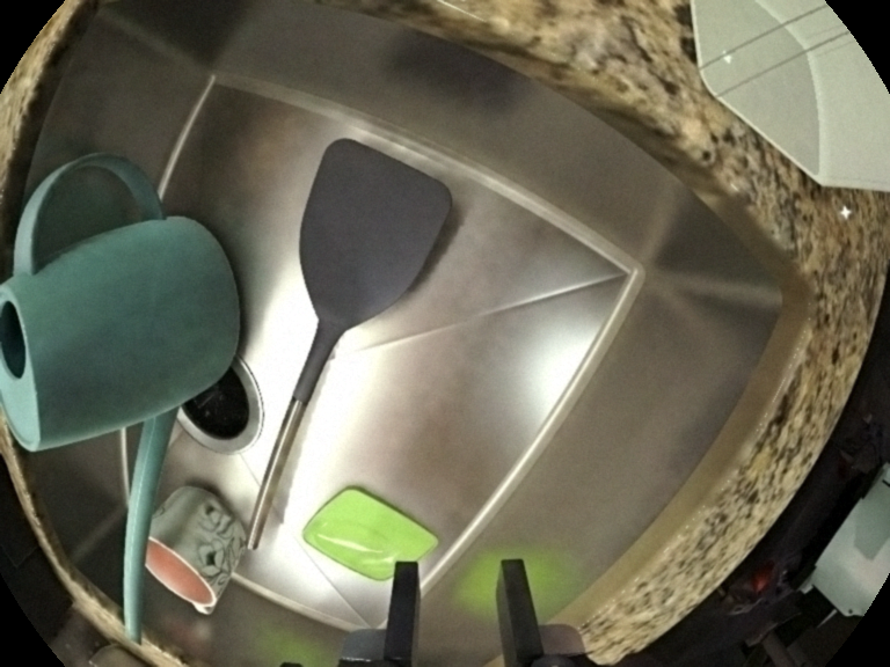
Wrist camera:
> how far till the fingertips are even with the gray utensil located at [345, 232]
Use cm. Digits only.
14.1
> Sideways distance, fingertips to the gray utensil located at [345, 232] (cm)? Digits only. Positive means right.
-6.7
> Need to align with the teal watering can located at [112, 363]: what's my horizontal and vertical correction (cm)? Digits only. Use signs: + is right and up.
(-17.2, 5.9)
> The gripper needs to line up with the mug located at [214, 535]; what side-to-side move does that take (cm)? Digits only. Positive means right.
-21.9
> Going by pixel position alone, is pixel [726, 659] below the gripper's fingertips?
yes
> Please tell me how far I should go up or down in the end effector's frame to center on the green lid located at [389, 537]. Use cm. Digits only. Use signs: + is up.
-14.9
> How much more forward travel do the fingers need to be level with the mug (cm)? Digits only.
11.4
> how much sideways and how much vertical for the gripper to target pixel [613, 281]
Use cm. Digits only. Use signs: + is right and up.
(11.9, 8.6)
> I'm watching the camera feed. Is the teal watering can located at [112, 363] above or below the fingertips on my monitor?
above
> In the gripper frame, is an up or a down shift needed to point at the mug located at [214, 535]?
down
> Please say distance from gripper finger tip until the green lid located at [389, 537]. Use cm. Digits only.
22.6
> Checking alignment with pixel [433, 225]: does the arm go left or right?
left
